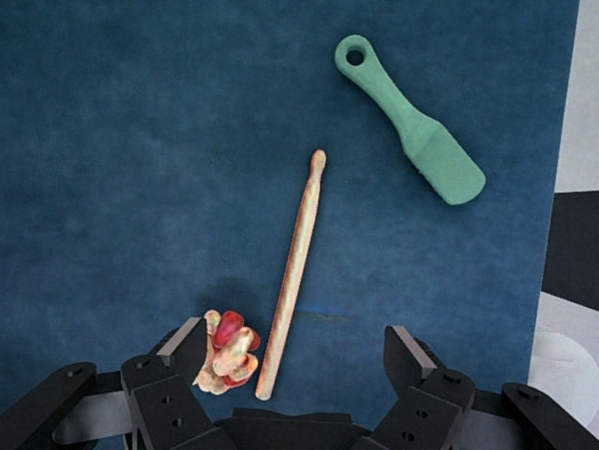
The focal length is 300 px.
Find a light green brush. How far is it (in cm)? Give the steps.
Location: (431, 156)
Endpoints: (340, 42), (472, 198)
Span in the image = √((472 − 340)² + (198 − 42)²) = 204 px
Actual span ≈ 17.0 cm
Distance from the camera = focal length × actual span ÷ span in the image = 300 × 17.0 ÷ 204 = 25.0 cm
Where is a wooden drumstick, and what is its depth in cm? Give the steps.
Location: (301, 254)
Endpoints: (262, 400), (322, 150)
Span in the image = √((322 − 262)² + (400 − 150)²) = 257 px
Actual span ≈ 23.7 cm
Distance from the camera = focal length × actual span ÷ span in the image = 300 × 23.7 ÷ 257 = 27.7 cm
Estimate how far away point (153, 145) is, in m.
0.284
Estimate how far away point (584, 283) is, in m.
0.360
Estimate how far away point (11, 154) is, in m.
0.294
